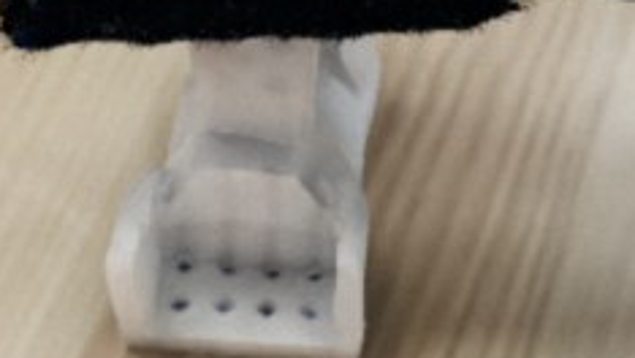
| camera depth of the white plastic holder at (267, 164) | 44.4 cm |
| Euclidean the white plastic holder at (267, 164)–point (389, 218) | 4.2 cm |
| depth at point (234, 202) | 44.7 cm |
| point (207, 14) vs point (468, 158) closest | point (207, 14) |
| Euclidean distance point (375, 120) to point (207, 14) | 8.5 cm |
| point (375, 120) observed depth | 49.9 cm |
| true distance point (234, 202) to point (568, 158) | 8.0 cm |
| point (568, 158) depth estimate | 49.0 cm |
